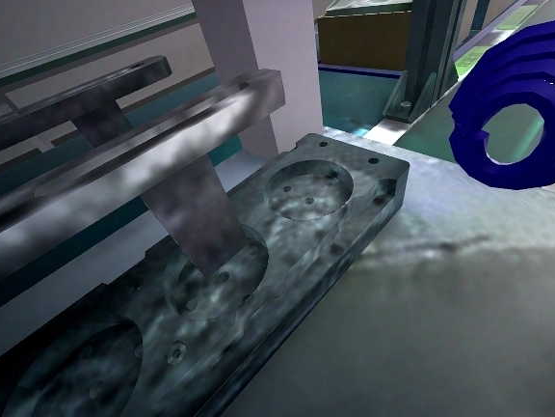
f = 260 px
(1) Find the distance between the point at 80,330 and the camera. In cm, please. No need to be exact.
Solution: 8 cm
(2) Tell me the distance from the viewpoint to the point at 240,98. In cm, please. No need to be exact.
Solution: 5 cm
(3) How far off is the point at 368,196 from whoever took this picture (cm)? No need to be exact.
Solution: 10 cm
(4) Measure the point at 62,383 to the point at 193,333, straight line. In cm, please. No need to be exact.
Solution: 4 cm
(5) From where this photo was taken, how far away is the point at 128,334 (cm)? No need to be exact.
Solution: 8 cm
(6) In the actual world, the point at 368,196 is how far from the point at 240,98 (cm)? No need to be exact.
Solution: 6 cm
